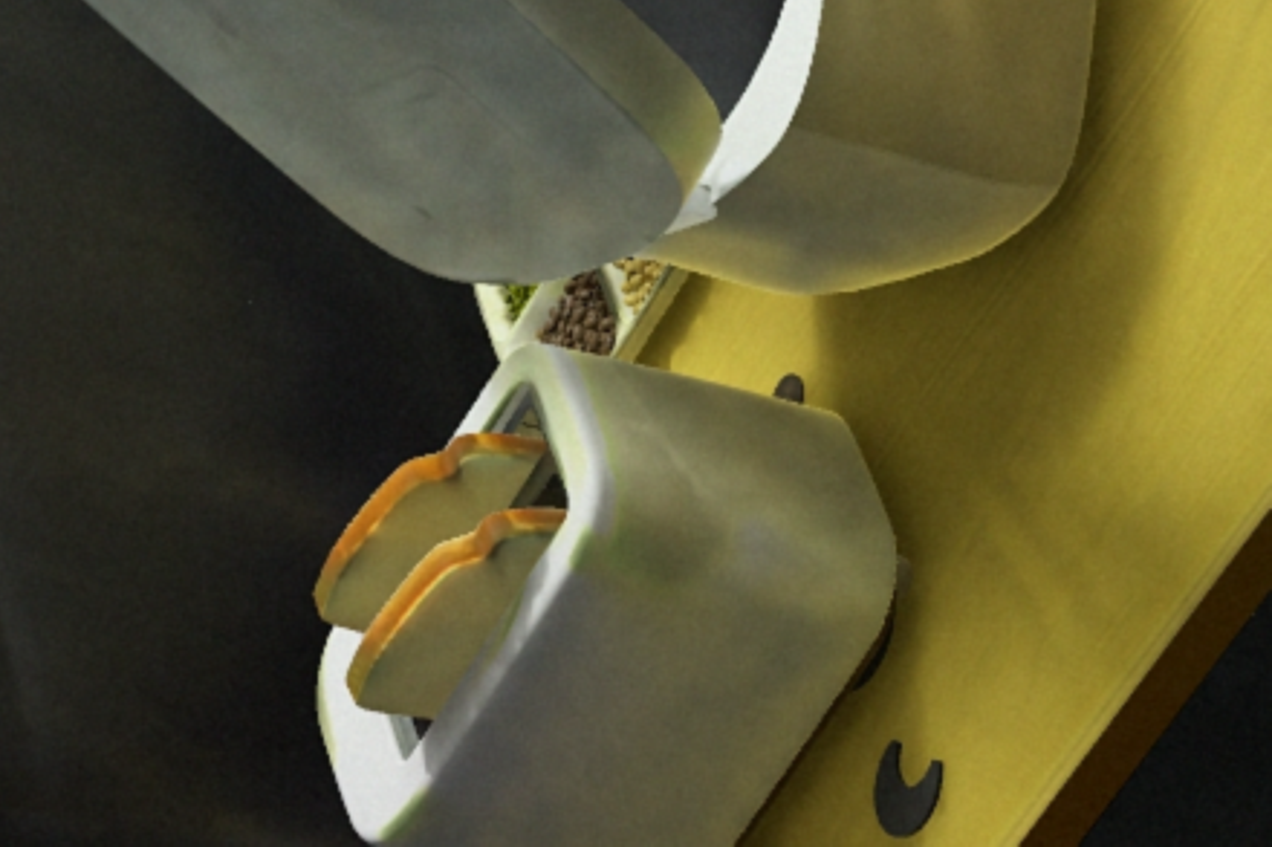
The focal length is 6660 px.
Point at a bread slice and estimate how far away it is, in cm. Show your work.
Position in the image: (429, 651)
Opposite edges: (377, 710), (510, 508)
Span in the image = √((510 - 377)² + (710 - 508)²) = 242 px
Physical span ≈ 10.6 cm
Depth = focal length × physical span / span in the image = 6660 × 10.6 / 242 = 291.7 cm
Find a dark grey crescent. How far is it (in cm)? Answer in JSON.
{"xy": [912, 802], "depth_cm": 275.1}
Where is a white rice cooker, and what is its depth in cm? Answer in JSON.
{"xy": [880, 27], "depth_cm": 268.2}
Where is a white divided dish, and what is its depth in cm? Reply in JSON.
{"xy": [637, 325], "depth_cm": 300.8}
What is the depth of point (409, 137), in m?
2.713
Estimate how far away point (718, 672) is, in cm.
277.7
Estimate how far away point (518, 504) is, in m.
2.788
